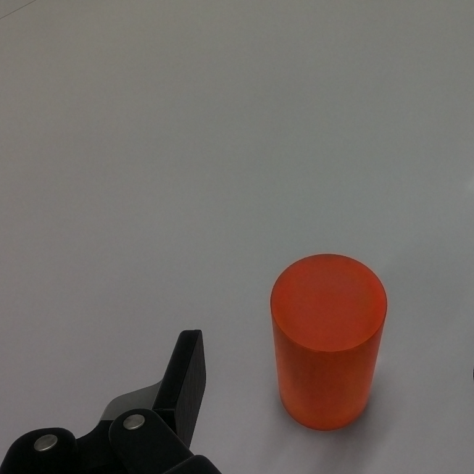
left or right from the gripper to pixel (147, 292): Left.
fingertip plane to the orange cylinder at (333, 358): 0.3 in.
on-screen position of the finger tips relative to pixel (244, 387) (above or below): Above.
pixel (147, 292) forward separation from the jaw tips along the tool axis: 4.4 in.
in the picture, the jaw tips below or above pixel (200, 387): Above.
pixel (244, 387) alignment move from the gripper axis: 1.7 in to the left and 3.0 in down.
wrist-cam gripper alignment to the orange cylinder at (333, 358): 0.0 in to the left and 0.7 in down.
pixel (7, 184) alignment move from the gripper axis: 8.3 in to the left and 0.5 in down.
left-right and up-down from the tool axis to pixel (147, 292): 4.0 in to the left and 2.0 in down.
